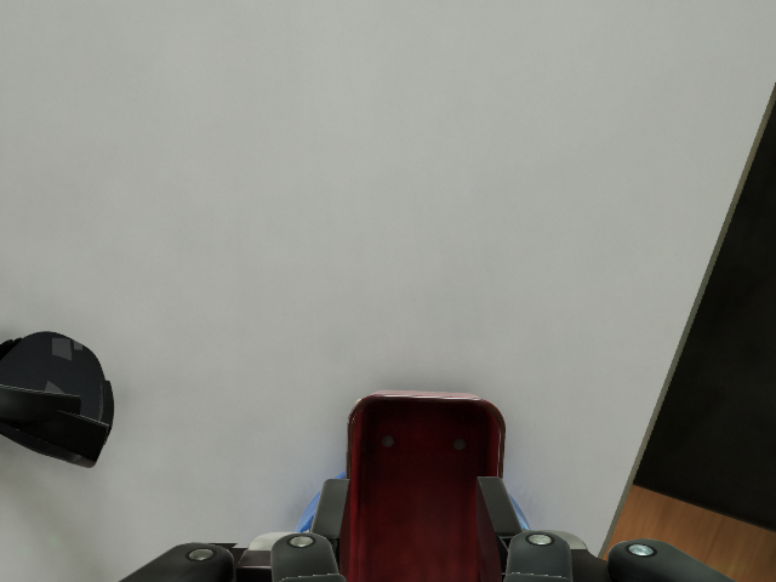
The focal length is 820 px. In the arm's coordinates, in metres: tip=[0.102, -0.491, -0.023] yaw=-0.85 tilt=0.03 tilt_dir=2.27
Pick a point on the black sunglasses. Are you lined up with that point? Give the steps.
Black sunglasses: pixel (52, 374)
Spot straight below the gripper: (412, 434)
Gap right in the picture ≈ -0.132 m
Gap up in the picture ≈ 0.015 m
Picture right, in the arm's axes = (cos(yaw), sin(yaw)) = (cos(-0.85), sin(-0.85)) = (0.660, -0.751)
Picture up, in the arm's axes = (-sin(yaw), cos(yaw)) = (0.751, 0.660)
Move = gap right * picture right + gap up * picture up = -0.132 * (0.660, -0.751) + 0.015 * (0.751, 0.660) = (-0.076, 0.109) m
New position = tip + move = (0.102, -0.491) + (-0.076, 0.109) = (0.026, -0.382) m
Distance to move = sqrt((-0.076)^2 + 0.109^2) = 0.133 m
Lined up (within 0.02 m)? 0.133 >= 0.02, so no
